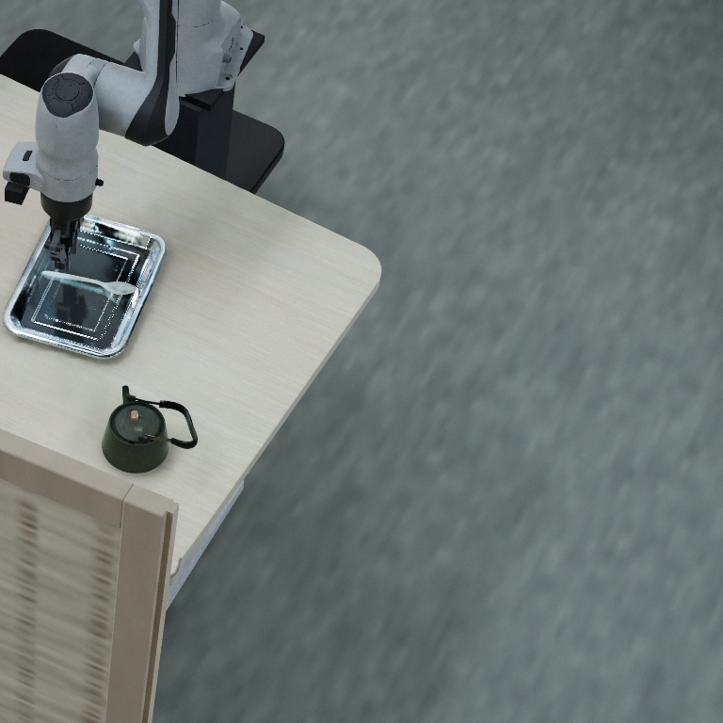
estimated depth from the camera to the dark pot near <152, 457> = 8.3 ft
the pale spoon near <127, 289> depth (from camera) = 9.0 ft
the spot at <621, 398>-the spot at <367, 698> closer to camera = the spot at <367, 698>
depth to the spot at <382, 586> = 10.9 ft
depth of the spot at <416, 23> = 14.1 ft
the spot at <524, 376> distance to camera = 12.1 ft
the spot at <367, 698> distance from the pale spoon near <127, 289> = 3.0 ft
